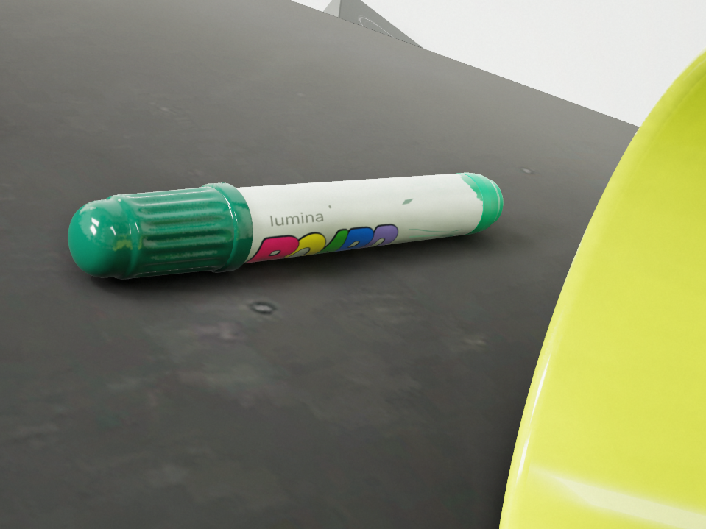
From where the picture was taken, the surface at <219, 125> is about 28 cm away.
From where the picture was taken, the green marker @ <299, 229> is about 20 cm away.
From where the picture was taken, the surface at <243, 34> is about 38 cm away.
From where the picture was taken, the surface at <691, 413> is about 14 cm away.
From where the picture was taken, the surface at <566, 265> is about 25 cm away.
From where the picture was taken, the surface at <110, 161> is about 23 cm away.
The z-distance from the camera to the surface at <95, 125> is 25 cm.
